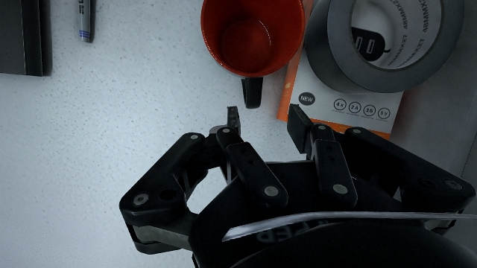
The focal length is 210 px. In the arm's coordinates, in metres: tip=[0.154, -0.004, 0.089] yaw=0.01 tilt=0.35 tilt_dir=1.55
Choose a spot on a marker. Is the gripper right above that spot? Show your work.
Marker: pixel (82, 4)
Going straight down, the gripper lands at: (249, 110)
Offset right in the image ~ -0.185 m
Offset up in the image ~ 0.125 m
Image right, in the arm's axes = (cos(yaw), sin(yaw)) = (cos(0.01), sin(0.01)) = (1.000, 0.010)
Image up, in the arm's axes = (-sin(yaw), cos(yaw)) = (-0.010, 1.000)
Move = offset right * image right + offset up * image up = -0.185 * (1.000, 0.010) + 0.125 * (-0.010, 1.000) = (-0.186, 0.123) m
Goal = tip + move = (0.154, -0.004) + (-0.186, 0.123) = (-0.032, 0.119) m
Length of the move = sqrt((-0.186)**2 + 0.123**2) = 0.223 m
Lined up (within 0.02 m)? 0.223 >= 0.02, so no
